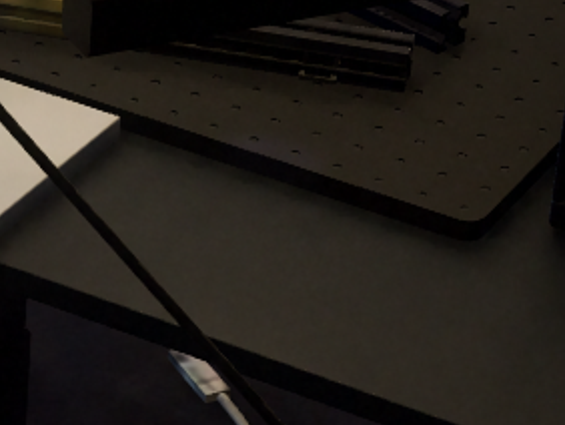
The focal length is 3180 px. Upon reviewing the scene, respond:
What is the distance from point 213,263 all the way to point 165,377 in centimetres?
153.6

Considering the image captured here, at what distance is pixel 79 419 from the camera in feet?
10.142

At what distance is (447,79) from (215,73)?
0.132 m

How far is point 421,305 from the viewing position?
162.2 centimetres

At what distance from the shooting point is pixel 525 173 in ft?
5.653

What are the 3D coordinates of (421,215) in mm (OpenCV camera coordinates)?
(73, 2, 1685)

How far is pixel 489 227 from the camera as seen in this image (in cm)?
169.2

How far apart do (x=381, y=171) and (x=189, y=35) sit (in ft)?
1.578

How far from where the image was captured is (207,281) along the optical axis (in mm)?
1625

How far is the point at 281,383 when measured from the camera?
61.90 inches

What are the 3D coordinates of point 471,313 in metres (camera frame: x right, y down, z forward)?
(0.096, 0.051, 1.620)

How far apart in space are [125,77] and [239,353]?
0.259m

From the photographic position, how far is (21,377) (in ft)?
6.821

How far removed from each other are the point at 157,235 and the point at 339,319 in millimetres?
117

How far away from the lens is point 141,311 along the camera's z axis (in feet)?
5.235

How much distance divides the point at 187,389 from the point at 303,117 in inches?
55.86

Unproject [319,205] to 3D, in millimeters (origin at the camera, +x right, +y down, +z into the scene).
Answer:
(20, -4, 1701)

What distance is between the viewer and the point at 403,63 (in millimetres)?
1780
